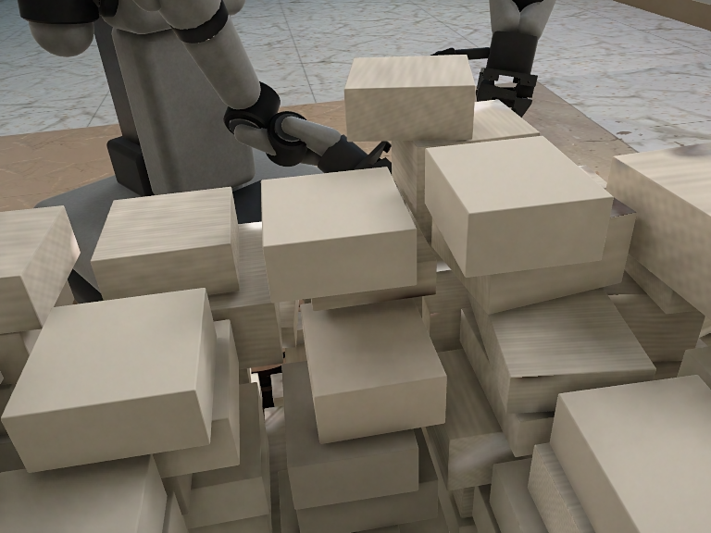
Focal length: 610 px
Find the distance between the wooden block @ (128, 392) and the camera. ~32.3 cm
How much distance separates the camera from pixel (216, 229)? ~46.3 cm
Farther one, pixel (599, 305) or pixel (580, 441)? pixel (599, 305)
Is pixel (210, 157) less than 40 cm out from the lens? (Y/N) N
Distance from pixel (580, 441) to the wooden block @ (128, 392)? ~24.8 cm
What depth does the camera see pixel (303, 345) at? ~63.4 cm
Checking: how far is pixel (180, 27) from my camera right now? ~64.1 cm
